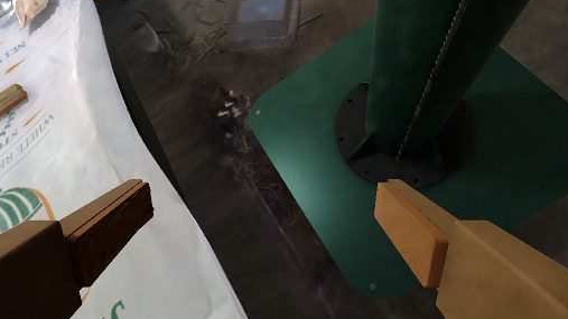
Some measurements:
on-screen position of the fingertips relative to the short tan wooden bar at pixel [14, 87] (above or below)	below
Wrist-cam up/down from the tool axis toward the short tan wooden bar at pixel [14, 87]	up
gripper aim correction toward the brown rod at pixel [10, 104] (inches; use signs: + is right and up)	-13.0, 0.2
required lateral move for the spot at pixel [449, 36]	right
